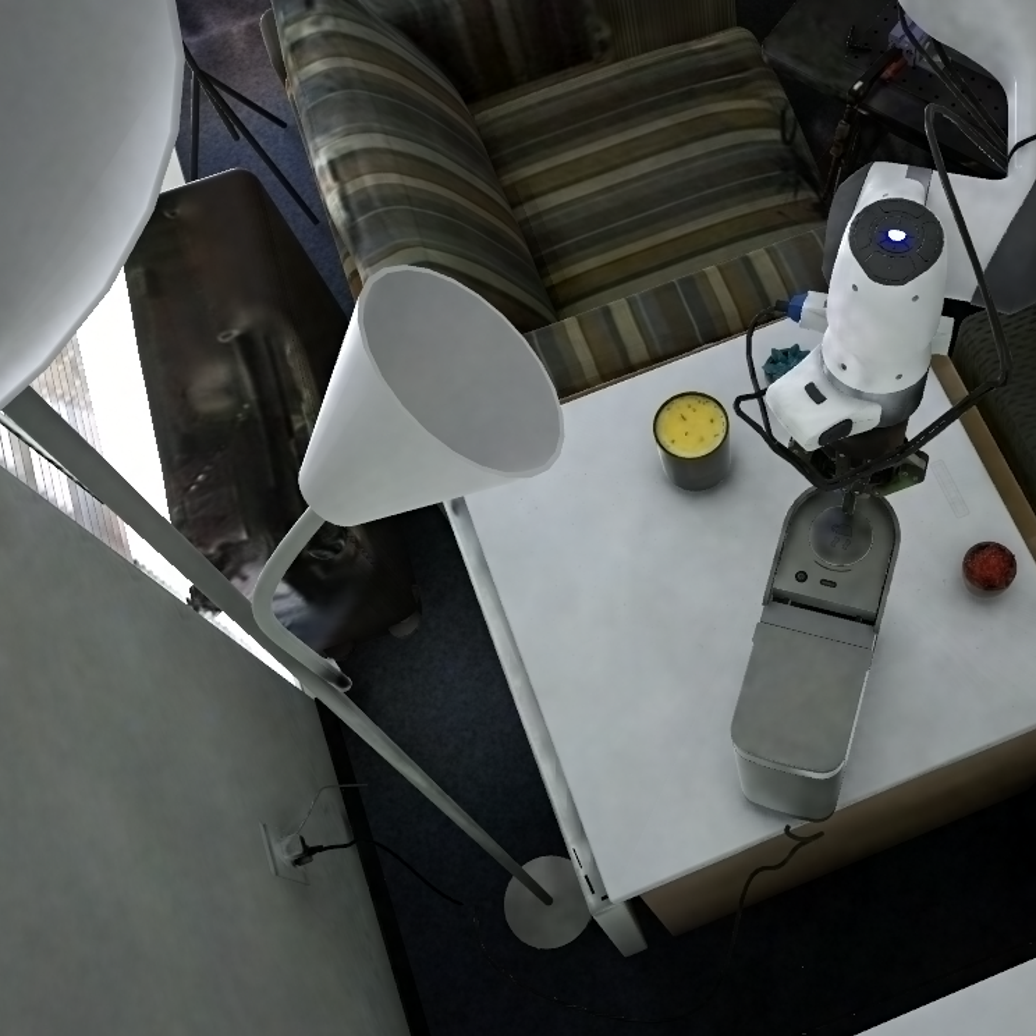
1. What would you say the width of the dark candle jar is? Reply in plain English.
Just about 0.09 meters.
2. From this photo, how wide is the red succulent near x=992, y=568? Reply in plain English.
Just about 0.06 meters.
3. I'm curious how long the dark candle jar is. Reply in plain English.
Looks like 0.13 meters.
